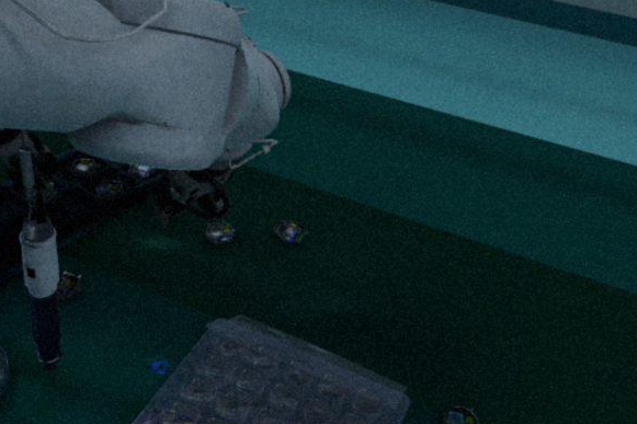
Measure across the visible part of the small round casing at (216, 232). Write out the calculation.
Real size ≈ 4.0 cm
Edges: (206, 234), (235, 230)
Size in the image = √((235 - 206)² + (234 - 230)²) = 29 px
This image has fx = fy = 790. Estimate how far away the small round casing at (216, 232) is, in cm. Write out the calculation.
Depth = focal length × real size / size in the image = 790 × 4.0 / 29 = 109.0 cm
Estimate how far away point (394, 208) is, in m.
1.15
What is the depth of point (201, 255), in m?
1.04
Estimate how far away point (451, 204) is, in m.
1.16
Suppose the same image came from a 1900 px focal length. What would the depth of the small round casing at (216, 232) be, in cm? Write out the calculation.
Depth = focal length × real size / size in the image = 1900 × 4.0 / 29 = 262.1 cm
